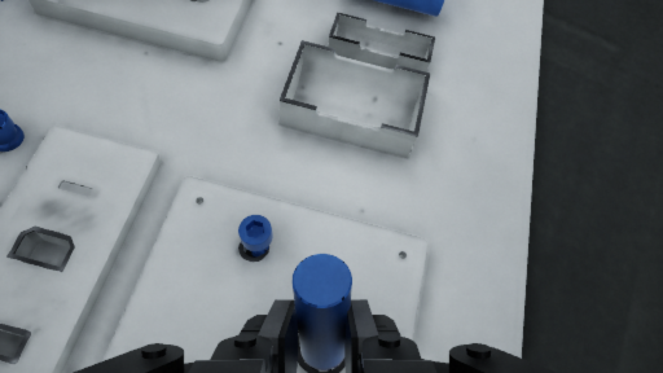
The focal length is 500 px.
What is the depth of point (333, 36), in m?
0.258
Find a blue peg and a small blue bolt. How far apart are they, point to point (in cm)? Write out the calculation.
Blue peg: at (328, 307), depth ~ 12.7 cm
Small blue bolt: at (253, 229), depth ~ 19.5 cm
Gap across the image ~ 3.3 cm
Depth gap = 19.5 - 12.7 = 6.8 cm
Distance = sqrt(gap across the image**2 + depth gap**2) = sqrt(3.3**2 + 6.8**2) = 7.6 cm
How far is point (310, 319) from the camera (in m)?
0.134
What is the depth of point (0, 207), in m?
0.204
